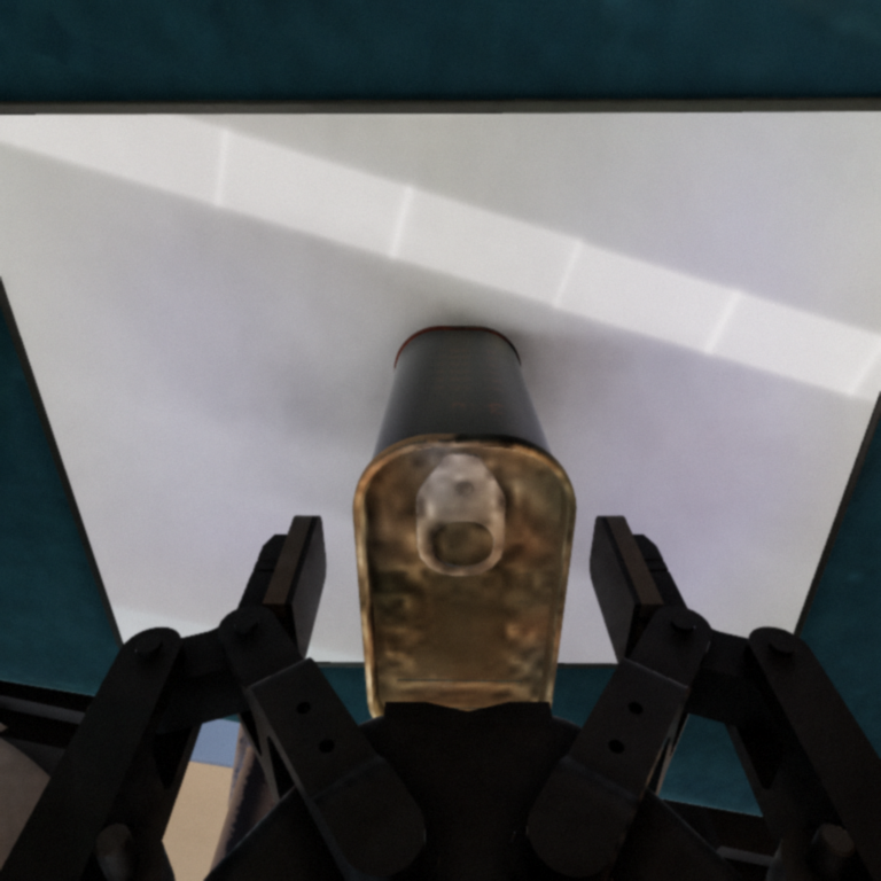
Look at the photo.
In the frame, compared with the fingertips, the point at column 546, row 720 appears lower.
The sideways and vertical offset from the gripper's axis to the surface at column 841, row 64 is 10.9 centimeters right and 11.9 centimeters up.
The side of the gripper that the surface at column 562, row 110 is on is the right.
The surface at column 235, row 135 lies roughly 13.4 centimeters from the fingertips.
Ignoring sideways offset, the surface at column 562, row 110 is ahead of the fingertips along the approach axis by 5.7 centimeters.
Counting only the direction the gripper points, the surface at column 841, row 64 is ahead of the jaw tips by 6.2 centimeters.
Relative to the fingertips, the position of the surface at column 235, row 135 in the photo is higher.
